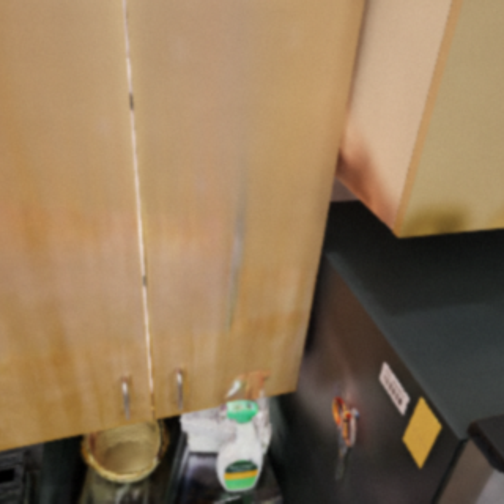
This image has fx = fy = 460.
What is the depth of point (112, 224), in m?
0.74
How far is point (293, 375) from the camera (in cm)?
109.1
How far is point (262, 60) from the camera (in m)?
0.68
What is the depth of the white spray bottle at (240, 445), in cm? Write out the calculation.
Real size ≈ 9.1 cm
Edge pixels: (222, 445), (261, 445)
Apparent size = 261 − 222 = 39 px
Distance = focal length × real size / apparent size = 460 × 9.1 / 39 = 107.3 cm
